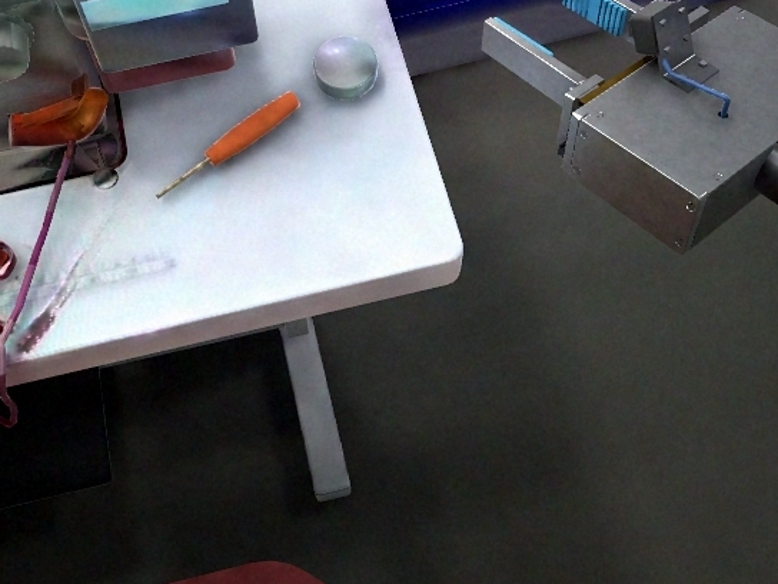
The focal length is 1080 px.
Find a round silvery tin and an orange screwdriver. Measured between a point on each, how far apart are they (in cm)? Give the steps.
Round silvery tin: pixel (348, 66), depth ≈ 75.6 cm
Orange screwdriver: pixel (258, 120), depth ≈ 73.7 cm
Offset across the image ≈ 7.3 cm
Depth offset = 75.6 − 73.7 = 1.9 cm
Distance = √(offset across the image² + depth offset²) = √(7.3² + 1.9²) = 7.5 cm
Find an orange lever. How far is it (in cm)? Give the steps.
Location: (72, 120)
Edge pixels: (12, 147), (107, 93)
Apparent size = √((107 − 12)² + (147 − 93)²) = 109 px
True size ≈ 7.0 cm
Distance from the camera = focal length × true size ÷ apparent size = 1080 × 7.0 ÷ 109 = 69.4 cm
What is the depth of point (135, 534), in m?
1.32
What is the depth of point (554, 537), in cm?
129.1
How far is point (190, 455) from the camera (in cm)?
136.1
